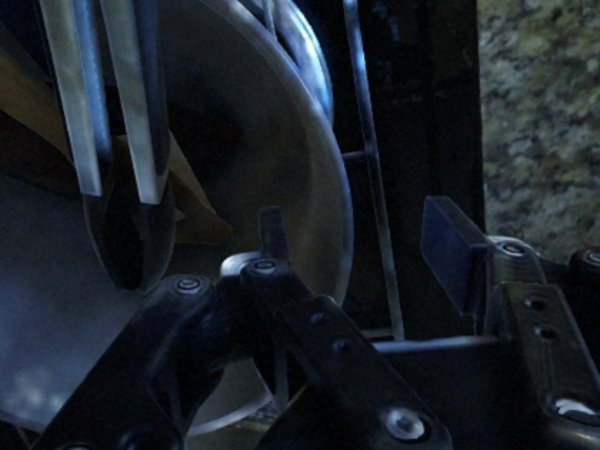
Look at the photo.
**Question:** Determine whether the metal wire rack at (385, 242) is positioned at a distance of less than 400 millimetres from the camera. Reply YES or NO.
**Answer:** YES

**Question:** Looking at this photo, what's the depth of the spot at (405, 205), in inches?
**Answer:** About 12.5 inches

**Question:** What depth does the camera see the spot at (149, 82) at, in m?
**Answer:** About 0.149 metres

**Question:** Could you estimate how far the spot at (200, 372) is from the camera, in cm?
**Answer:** About 12.0 centimetres

